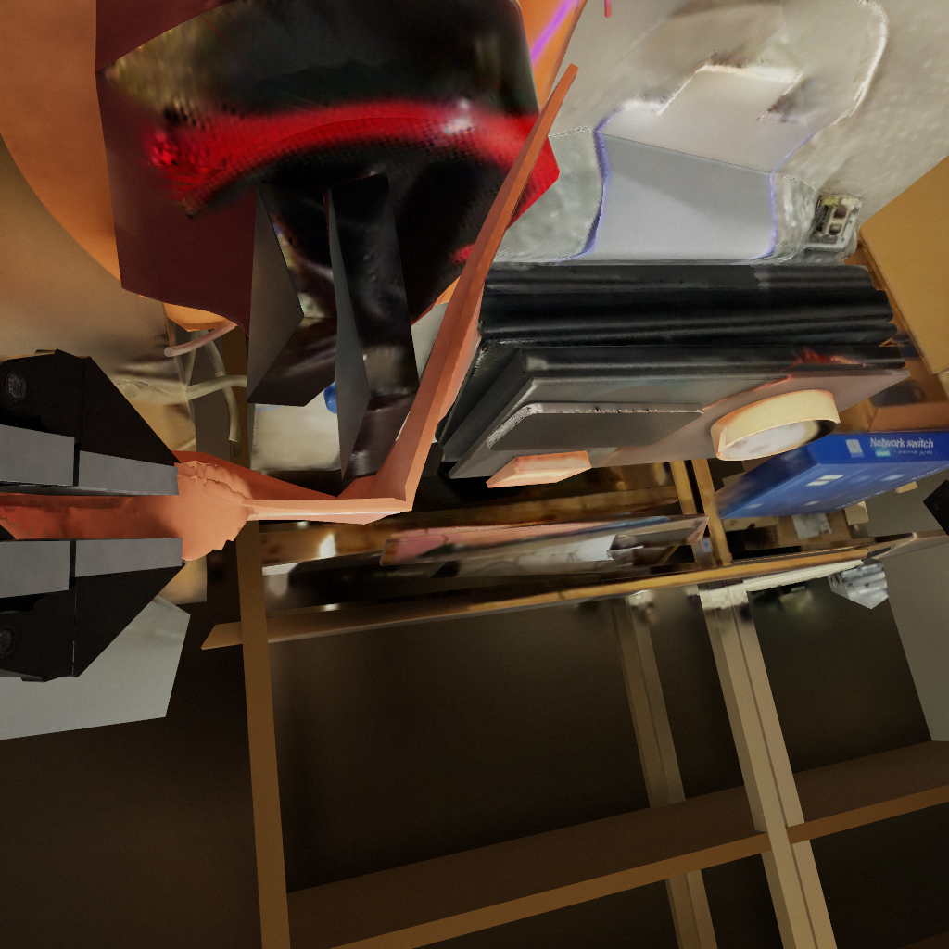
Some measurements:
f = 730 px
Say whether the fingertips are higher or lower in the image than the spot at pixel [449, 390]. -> The fingertips are lower in the image.
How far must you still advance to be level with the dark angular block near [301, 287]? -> Estimated 2.0 in.
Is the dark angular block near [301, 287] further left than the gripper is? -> No
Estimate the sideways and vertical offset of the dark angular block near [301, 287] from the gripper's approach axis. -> Go 0.8 in to the right and 2.7 in up.
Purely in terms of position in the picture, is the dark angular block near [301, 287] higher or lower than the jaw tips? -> The dark angular block near [301, 287] is higher in the picture.
